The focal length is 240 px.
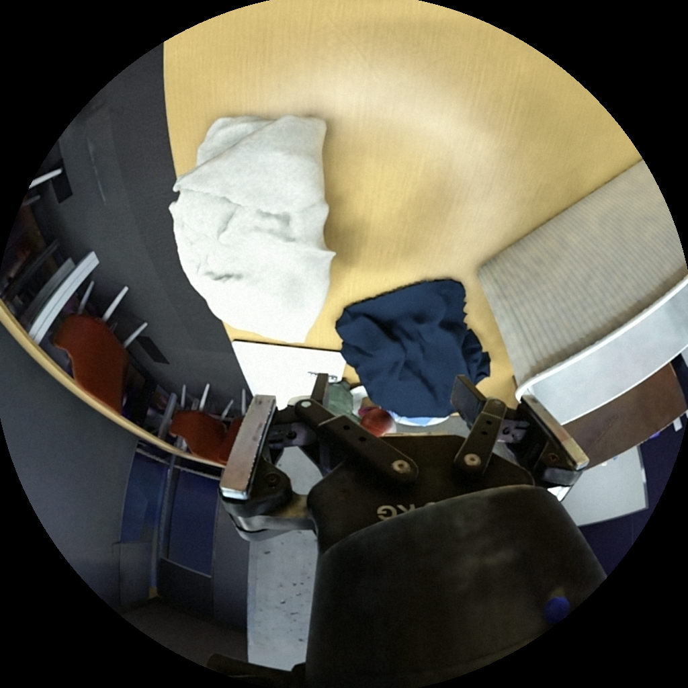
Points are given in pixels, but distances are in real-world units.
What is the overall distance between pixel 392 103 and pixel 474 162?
93mm

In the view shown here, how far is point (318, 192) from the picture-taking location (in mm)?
147

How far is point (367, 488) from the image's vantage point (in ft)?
0.222

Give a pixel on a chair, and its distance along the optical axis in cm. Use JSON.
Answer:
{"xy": [93, 353], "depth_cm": 85.4}

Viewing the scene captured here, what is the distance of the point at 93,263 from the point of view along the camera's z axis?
914 mm

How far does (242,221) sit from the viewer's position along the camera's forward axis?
15.7 centimetres

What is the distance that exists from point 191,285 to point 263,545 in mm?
1341

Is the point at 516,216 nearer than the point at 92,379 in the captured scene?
Yes

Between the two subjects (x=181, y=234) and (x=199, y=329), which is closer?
(x=181, y=234)

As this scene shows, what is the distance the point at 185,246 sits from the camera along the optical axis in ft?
0.645

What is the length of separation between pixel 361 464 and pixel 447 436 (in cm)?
4.1

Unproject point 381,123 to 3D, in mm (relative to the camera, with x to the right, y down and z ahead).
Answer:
(32, -186, 143)

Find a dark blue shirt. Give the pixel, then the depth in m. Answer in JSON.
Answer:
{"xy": [420, 367], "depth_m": 0.356}

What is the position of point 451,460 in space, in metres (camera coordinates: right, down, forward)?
(0.040, 0.043, 0.077)

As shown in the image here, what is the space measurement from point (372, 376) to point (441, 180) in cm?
28.3

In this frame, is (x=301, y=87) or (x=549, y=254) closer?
(x=301, y=87)

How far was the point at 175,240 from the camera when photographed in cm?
95.6

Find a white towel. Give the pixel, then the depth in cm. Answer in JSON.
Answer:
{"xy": [239, 244], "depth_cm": 17.4}

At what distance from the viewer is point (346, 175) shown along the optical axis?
18.6cm

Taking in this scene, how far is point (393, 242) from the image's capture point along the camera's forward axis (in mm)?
242
